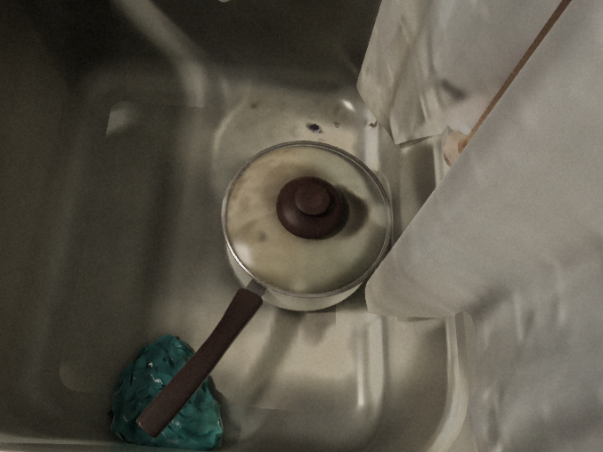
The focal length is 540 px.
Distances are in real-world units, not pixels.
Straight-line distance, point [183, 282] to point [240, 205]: 13 cm.
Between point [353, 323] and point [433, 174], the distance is 23 cm.
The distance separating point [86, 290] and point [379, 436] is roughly 37 cm.
